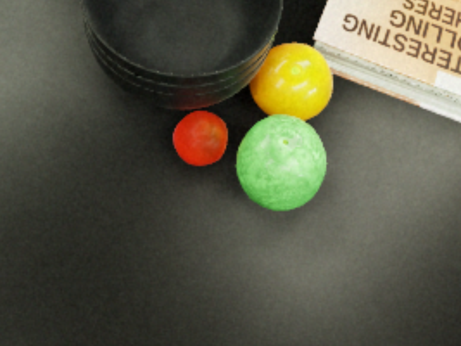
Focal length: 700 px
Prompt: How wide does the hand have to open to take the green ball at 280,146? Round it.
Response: 7 centimetres.

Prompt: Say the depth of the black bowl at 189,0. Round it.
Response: 67 centimetres.

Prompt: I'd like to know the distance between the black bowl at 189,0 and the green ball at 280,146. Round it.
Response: 19 centimetres.

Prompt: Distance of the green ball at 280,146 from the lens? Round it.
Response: 56 centimetres.

